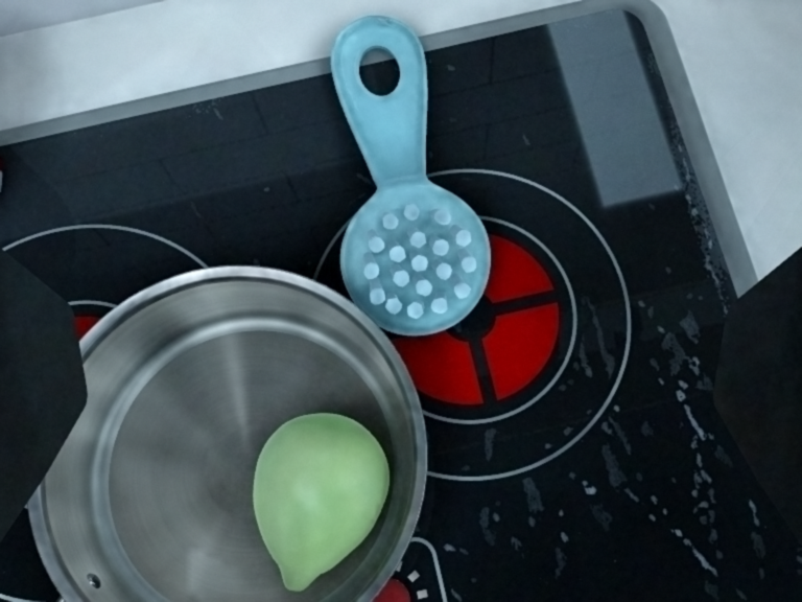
Prompt: In the gripper frame, what is the left/right and up/down move toward the green fruit located at <315, 459>? I need it in m. No need to be exact.
Response: Left by 0.02 m, down by 0.08 m.

Prompt: With a tolerance of 0.027 m, is the gripper pointed at the light blue utensil located at <388, 270>? True or false?
Response: False.

Prompt: What is the separation between the fingertips and the surface at <320, 194>? I need it in m. No need to be exact.
Response: ~0.18 m.

Prompt: How far away from the fingertips is the surface at <278, 263>? I need it in m. No need to be exact.
Response: ~0.18 m.

